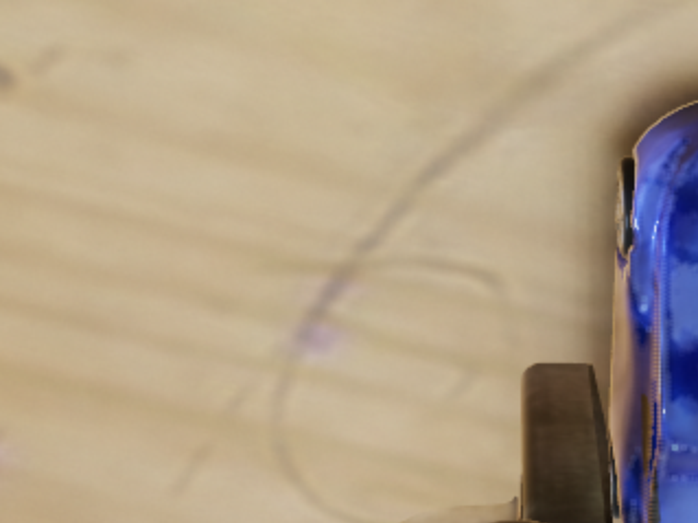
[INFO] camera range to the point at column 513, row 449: 230mm.
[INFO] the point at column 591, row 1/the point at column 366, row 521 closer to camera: The point at column 591, row 1.
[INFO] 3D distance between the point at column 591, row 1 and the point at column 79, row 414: 91mm.
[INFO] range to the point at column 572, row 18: 189mm.
